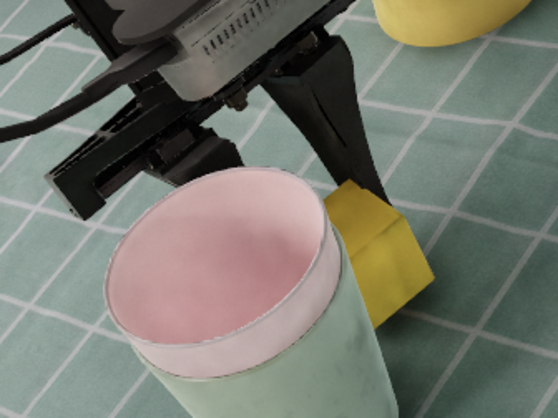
**Question:** How far away does the spot at pixel (234, 294) sit from the point where this was shot, in cm?
**Answer:** 61.0 cm

**Question:** Does the green cup at pixel (306, 415) appear closer to the camera than the spot at pixel (73, 392) in this picture?
**Answer:** yep

**Question:** depth of the pink cup at pixel (193, 282)
In cm, please.
**Answer:** 60.1 cm

**Question:** From this vantage point, how far off is the spot at pixel (218, 106), in cm?
**Answer:** 63.1 cm

**Question:** How far from the camera would you say the spot at pixel (382, 246) is, in cm?
**Answer:** 62.3 cm

